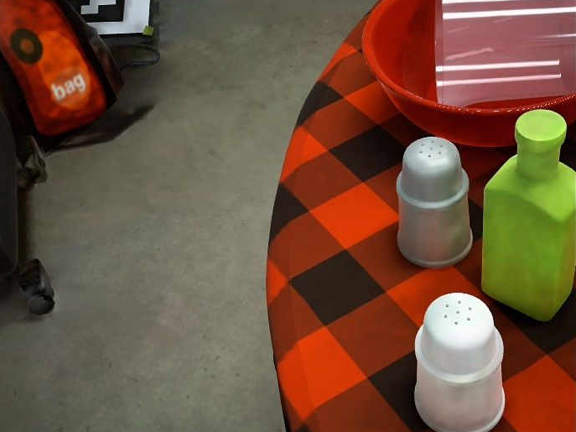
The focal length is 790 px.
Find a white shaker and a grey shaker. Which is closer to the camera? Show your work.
White shaker: at (454, 349), depth: about 33.4 cm
Grey shaker: at (433, 209), depth: about 41.5 cm
Depths: 33.4 < 41.5
Closer: white shaker
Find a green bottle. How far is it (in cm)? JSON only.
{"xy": [526, 219], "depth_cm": 36.5}
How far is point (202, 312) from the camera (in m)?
1.406
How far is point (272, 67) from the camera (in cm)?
187.1
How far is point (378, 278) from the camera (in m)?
0.450
